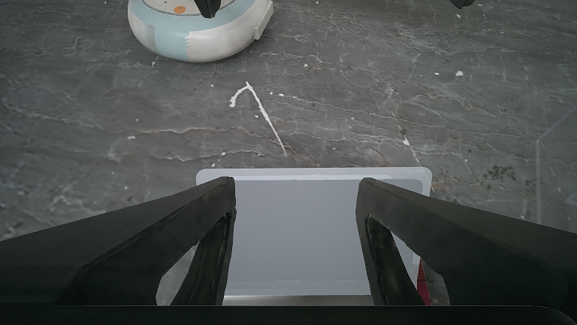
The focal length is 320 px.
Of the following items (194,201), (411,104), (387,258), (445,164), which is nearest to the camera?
(194,201)

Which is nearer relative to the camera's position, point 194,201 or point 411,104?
point 194,201

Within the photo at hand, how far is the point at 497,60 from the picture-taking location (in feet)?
0.790

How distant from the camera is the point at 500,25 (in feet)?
0.858

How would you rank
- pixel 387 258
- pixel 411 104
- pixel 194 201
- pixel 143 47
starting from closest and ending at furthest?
pixel 194 201, pixel 387 258, pixel 411 104, pixel 143 47

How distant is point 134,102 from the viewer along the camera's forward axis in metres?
0.224

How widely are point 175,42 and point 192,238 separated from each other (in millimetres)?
190

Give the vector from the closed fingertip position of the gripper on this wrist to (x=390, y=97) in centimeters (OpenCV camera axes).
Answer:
(6.9, -5.7, 11.4)

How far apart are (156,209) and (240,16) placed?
0.198 metres

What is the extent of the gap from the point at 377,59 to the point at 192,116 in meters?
0.143

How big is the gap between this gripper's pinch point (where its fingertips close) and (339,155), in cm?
9.6

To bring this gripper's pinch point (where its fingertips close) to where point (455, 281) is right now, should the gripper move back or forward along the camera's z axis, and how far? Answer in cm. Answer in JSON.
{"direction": "back", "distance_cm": 6.0}

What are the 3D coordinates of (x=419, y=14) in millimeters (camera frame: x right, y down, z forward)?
(111, -125, 271)

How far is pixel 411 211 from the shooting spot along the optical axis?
0.066 m

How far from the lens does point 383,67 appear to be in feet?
0.783

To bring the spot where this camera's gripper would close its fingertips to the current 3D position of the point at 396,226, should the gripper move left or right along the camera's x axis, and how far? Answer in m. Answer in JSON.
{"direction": "right", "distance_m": 0.022}

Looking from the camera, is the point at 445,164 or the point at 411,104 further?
the point at 411,104

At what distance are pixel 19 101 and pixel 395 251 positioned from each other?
268mm

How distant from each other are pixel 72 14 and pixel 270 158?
23.1cm

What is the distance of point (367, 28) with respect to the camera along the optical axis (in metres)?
0.262

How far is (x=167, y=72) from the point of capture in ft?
0.784

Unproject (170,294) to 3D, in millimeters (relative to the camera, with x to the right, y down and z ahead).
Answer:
(-59, 66, 159)

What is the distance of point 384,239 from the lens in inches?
3.80

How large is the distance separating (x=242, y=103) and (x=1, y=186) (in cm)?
15.4

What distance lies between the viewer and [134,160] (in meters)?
0.199

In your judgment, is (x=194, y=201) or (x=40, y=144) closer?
(x=194, y=201)

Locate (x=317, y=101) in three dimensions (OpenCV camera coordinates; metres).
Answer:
(0.020, -0.042, 0.222)
